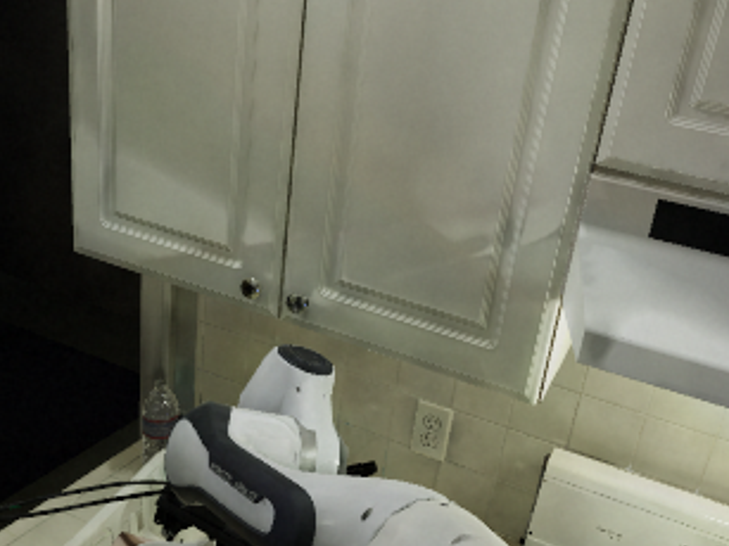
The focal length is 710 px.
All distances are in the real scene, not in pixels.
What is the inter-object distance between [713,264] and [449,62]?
0.366 metres

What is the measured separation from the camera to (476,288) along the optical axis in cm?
86.2

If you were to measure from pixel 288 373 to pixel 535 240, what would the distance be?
31.8 cm

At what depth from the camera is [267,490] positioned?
0.578 metres

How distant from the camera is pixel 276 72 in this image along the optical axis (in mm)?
907

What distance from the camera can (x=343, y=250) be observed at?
93.4 centimetres

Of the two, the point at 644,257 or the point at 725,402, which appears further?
the point at 644,257

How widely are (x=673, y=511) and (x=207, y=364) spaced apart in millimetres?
953

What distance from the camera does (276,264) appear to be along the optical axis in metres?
0.994

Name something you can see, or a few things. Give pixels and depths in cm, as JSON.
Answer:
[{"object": "cabinet door", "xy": [440, 217], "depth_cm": 85.7}]

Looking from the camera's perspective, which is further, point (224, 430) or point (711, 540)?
point (711, 540)

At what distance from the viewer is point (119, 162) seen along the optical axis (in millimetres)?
1069

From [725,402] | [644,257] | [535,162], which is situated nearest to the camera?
[725,402]

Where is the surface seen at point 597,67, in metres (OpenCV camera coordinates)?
(0.246, -0.218, 0.726)

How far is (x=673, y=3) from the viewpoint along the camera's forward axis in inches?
26.67

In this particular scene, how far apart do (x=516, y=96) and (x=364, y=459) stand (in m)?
0.868

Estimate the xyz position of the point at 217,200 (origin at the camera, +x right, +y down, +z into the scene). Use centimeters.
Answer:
(-20.1, -10.0, 100.7)

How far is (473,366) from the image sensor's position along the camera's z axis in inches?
35.20
